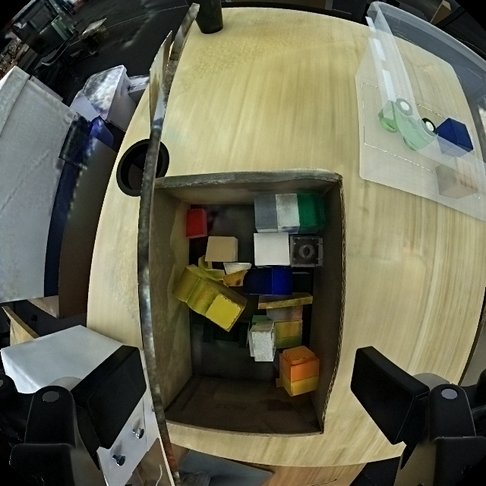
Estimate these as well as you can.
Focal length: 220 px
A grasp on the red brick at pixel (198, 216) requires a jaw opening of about 0.02 meters.
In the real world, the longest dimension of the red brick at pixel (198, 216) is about 0.03 meters.
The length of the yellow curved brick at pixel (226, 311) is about 0.07 meters.
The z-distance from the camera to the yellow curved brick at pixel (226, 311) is 0.20 meters.
